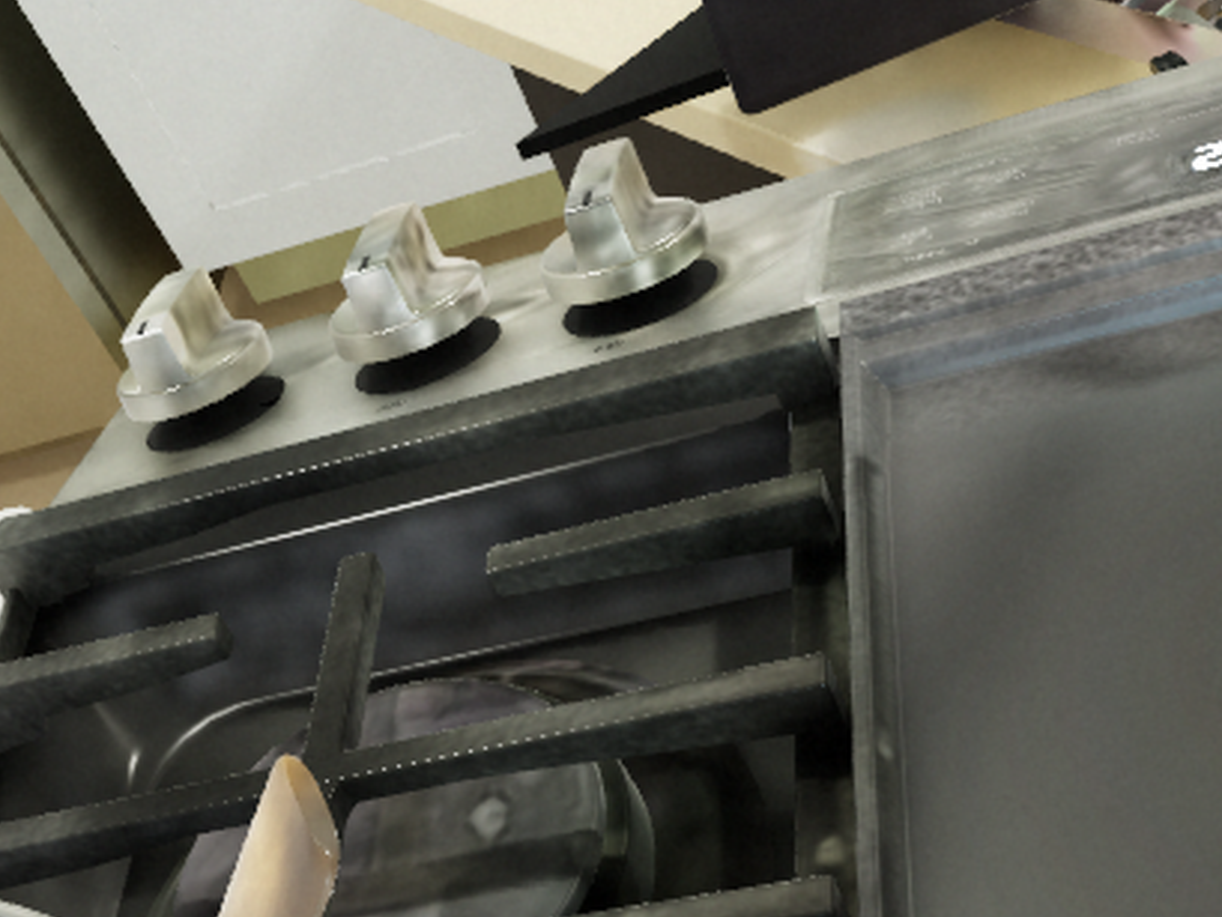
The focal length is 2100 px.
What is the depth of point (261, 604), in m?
0.613
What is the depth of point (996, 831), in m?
0.414
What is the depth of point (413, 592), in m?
0.598
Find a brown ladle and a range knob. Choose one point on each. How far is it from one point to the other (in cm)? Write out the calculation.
Brown ladle: pixel (294, 819), depth: about 23.7 cm
Range knob: pixel (195, 330), depth: about 66.3 cm
Gap in the image plane: about 14.5 cm
Depth gap = 66.3 - 23.7 = 42.6 cm
Total distance = sqrt(gap in the image plane^2 + depth gap^2) = sqrt(14.5^2 + 42.6^2) = 45.0 cm
